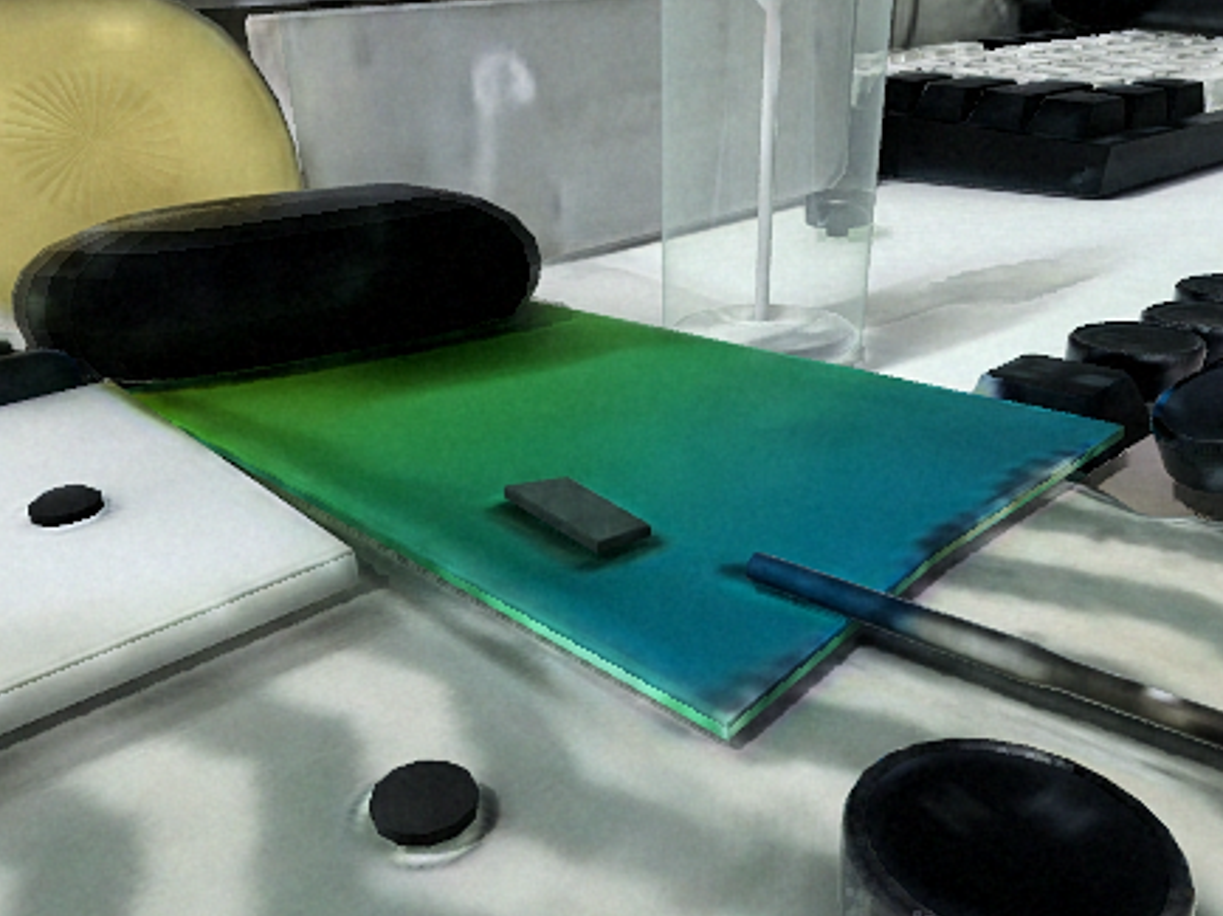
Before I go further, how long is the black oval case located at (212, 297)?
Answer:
80 mm or so.
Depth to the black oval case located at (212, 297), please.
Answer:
Depth: 146 mm.
